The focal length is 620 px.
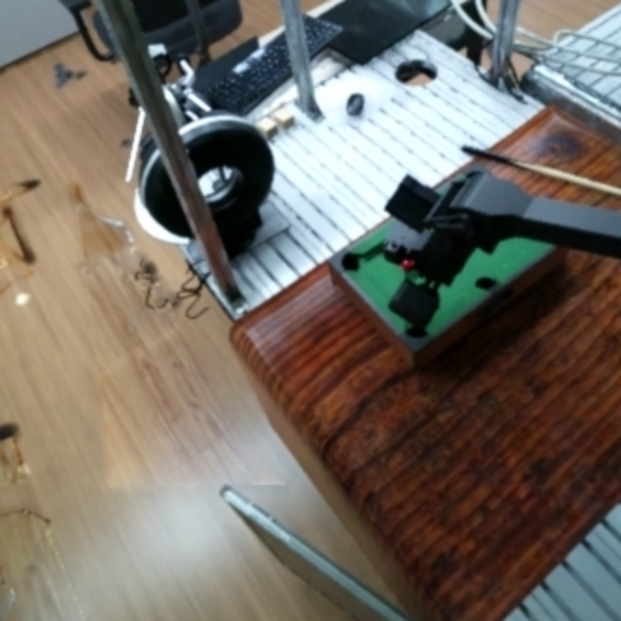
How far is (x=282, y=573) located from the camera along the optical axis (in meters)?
1.583

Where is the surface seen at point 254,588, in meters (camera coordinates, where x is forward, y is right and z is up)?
(1.575, -0.133, -0.667)

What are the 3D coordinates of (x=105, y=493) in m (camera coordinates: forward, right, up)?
(1.750, -0.554, -0.490)

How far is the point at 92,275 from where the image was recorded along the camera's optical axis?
2.159 m

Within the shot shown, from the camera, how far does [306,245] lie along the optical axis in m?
1.170

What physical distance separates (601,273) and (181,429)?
1.223 meters

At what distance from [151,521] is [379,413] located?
967 millimetres

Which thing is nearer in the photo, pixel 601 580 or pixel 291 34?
pixel 601 580

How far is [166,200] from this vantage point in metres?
1.032

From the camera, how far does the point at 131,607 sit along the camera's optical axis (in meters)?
1.593

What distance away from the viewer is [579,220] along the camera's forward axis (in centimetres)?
64.5

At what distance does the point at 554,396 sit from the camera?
952mm

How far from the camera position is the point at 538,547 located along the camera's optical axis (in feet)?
2.792

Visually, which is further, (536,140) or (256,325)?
(536,140)

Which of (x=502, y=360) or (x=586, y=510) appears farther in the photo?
(x=502, y=360)

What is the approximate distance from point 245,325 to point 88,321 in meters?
1.142

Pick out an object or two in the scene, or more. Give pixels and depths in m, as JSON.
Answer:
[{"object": "wooden cue stick", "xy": [500, 159], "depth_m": 1.200}, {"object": "white paper", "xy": [358, 84], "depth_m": 1.392}]

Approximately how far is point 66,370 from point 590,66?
168.1cm
